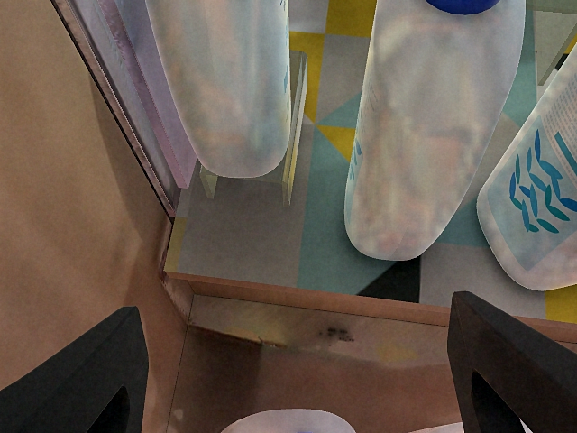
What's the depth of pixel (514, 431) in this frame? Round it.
about 10 centimetres
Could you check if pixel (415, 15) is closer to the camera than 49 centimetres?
yes
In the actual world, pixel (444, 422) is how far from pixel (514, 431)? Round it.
about 44 centimetres
